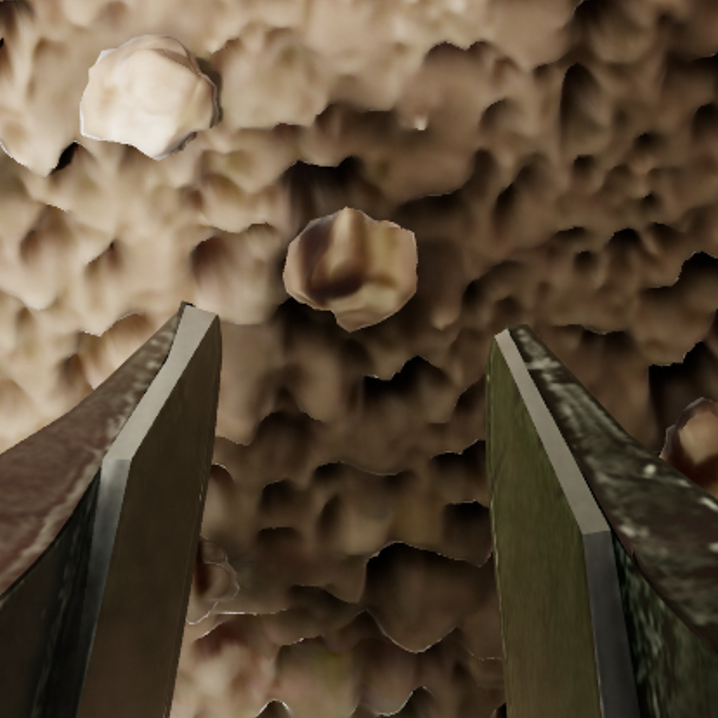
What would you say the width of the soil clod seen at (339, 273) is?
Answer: 0.020 m
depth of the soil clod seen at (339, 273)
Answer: 0.164 m
